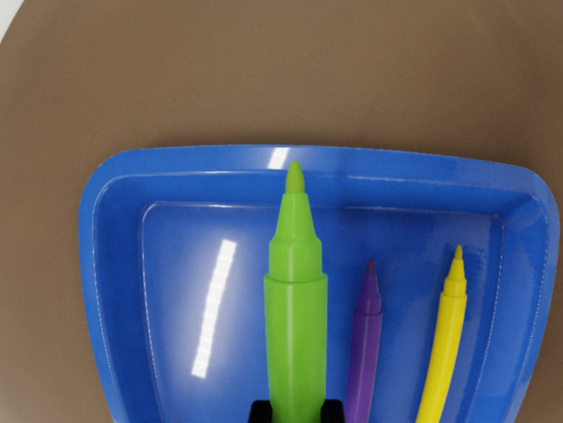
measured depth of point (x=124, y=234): 0.144 meters.
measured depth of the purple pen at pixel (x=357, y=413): 0.126 meters.
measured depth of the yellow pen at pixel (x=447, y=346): 0.124 meters.
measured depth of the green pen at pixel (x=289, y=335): 0.059 meters.
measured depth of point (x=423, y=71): 0.143 meters.
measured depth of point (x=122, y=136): 0.158 meters.
